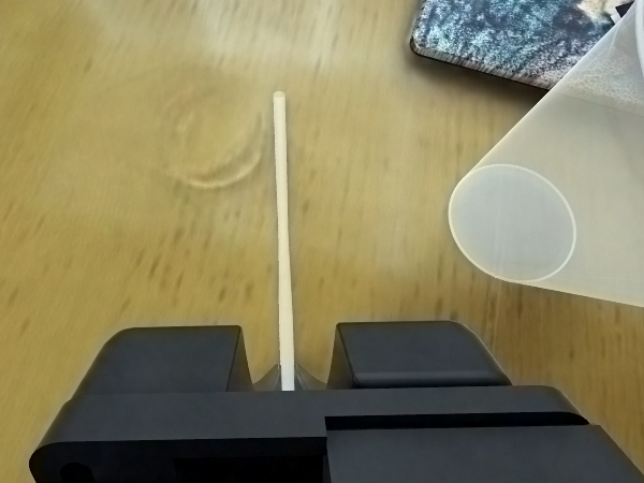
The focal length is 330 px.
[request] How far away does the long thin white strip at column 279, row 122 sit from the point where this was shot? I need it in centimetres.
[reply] ~16.7 cm
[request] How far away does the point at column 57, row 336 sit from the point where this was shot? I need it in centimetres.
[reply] ~15.2 cm
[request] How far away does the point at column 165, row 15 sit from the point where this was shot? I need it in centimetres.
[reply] ~17.5 cm
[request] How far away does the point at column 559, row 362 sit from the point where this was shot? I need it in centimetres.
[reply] ~17.5 cm
